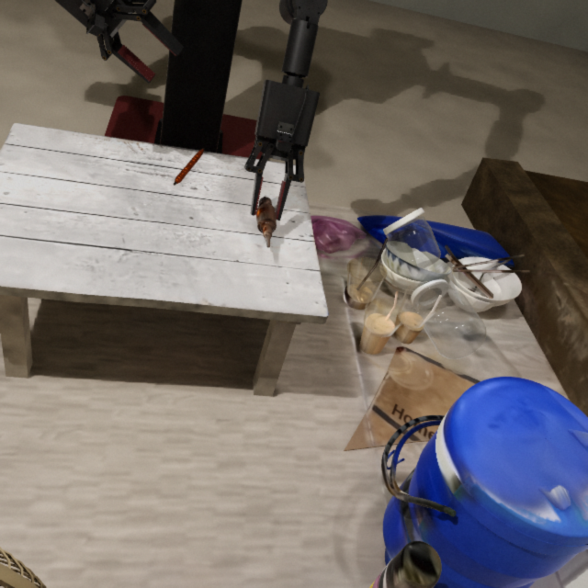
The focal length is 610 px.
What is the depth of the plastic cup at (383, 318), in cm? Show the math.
Real span ≈ 12.2 cm
Edges: (379, 352), (386, 298)
Span in pixels = √((386 - 379)² + (352 - 298)²) = 54 px
Depth = focal length · real span / span in pixels = 610 · 12.2 / 54 = 137.8 cm
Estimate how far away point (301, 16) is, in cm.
102.4
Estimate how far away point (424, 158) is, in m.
2.171
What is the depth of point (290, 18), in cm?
106.7
